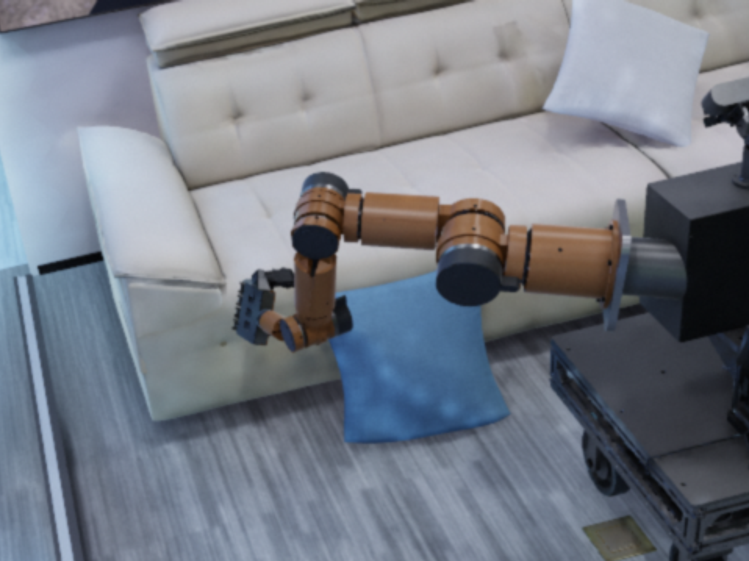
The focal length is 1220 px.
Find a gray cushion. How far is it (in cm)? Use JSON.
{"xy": [632, 92], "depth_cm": 328.6}
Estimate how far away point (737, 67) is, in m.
3.680
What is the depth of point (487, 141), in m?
3.495
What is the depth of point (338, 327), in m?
2.594
